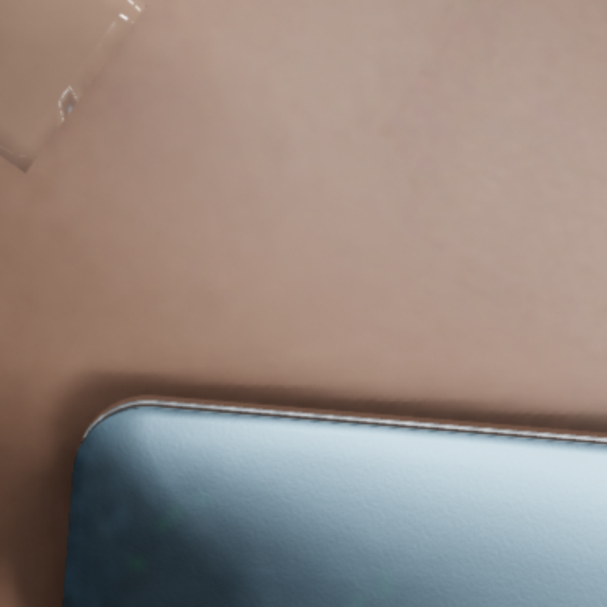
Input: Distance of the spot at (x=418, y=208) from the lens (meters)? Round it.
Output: Roughly 0.19 metres
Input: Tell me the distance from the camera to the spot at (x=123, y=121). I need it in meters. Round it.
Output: Roughly 0.19 metres
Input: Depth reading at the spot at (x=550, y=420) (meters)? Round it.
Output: Roughly 0.20 metres
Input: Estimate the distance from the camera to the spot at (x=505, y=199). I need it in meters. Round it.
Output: Roughly 0.19 metres
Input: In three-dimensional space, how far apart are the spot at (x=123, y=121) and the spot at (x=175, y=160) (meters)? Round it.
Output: Roughly 0.01 metres
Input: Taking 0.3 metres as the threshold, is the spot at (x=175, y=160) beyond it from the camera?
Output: Nope
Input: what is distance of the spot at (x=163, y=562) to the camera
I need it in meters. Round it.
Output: Roughly 0.18 metres
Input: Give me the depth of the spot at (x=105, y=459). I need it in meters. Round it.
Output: Roughly 0.18 metres
